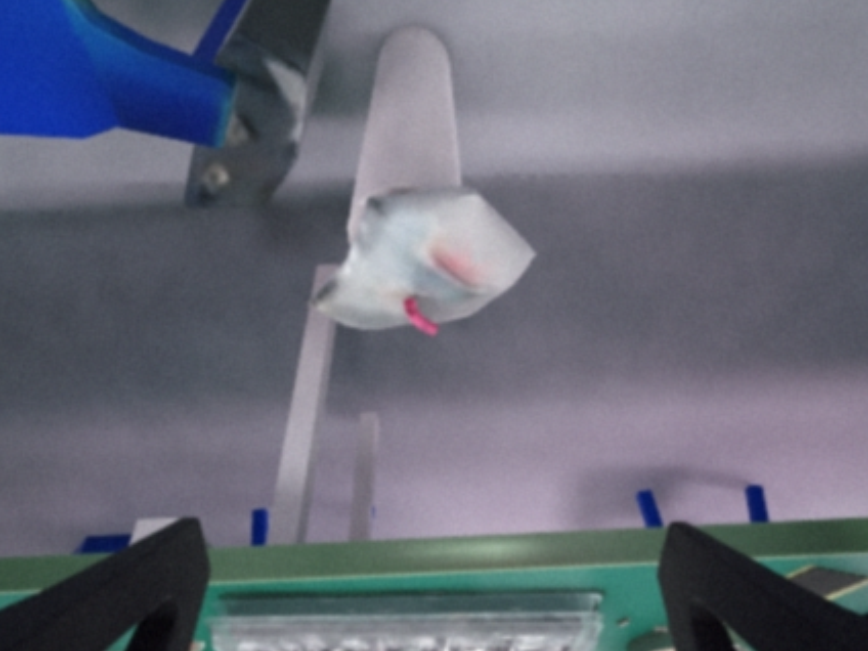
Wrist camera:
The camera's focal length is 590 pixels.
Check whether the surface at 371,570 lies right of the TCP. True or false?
False.
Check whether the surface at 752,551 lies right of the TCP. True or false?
True.
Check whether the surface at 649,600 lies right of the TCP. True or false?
True.
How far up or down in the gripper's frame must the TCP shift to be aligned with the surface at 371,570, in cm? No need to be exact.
Down by 24 centimeters.
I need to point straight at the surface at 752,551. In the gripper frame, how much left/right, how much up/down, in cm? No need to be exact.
Right by 23 centimeters, down by 22 centimeters.
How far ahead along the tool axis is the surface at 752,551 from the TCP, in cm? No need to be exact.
Roughly 24 centimeters.
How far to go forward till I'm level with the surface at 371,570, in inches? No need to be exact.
Roughly 9 inches.
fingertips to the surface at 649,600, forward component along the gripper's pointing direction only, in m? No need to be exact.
Roughly 0.26 meters.
